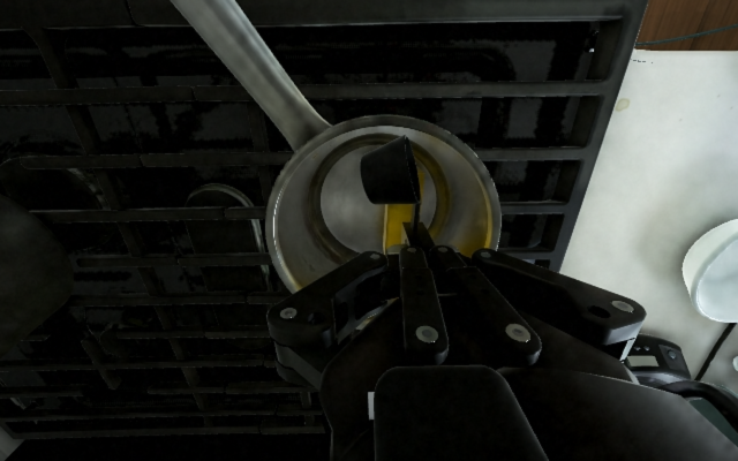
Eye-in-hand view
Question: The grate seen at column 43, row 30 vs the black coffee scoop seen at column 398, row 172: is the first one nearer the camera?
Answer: No

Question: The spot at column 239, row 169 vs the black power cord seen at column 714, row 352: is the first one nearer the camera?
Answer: Yes

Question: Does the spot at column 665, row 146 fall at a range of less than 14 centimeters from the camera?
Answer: No

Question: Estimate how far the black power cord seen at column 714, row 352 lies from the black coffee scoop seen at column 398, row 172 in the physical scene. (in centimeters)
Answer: 58.0 centimeters

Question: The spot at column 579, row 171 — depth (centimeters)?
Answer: 23.8 centimeters

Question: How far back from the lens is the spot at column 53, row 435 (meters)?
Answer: 0.394 meters

